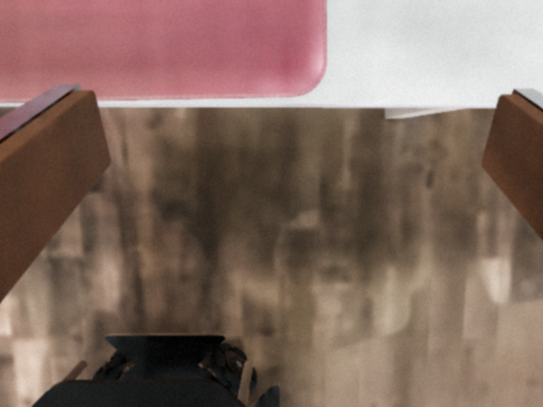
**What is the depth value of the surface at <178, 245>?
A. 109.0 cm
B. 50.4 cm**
A

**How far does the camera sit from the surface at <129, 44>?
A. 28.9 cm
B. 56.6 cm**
A

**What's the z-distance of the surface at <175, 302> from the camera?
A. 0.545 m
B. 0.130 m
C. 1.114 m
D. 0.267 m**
C

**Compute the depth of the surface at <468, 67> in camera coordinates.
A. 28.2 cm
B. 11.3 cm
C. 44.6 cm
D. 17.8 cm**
A

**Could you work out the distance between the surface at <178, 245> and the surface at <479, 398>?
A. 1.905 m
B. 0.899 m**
B

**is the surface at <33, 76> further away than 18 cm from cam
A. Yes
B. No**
A

